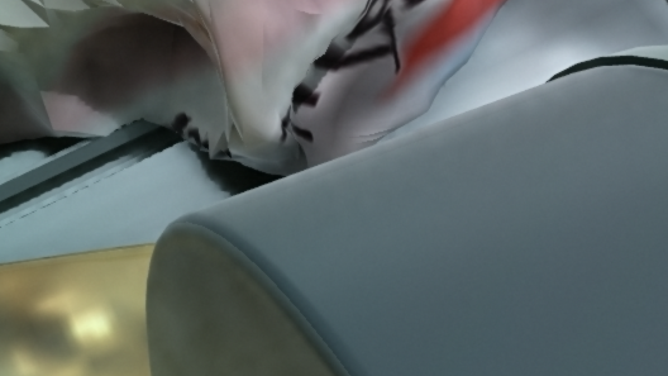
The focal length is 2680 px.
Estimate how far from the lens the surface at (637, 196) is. around 22.2 cm
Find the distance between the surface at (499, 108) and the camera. around 26.2 cm
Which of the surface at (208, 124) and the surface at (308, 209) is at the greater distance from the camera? the surface at (208, 124)
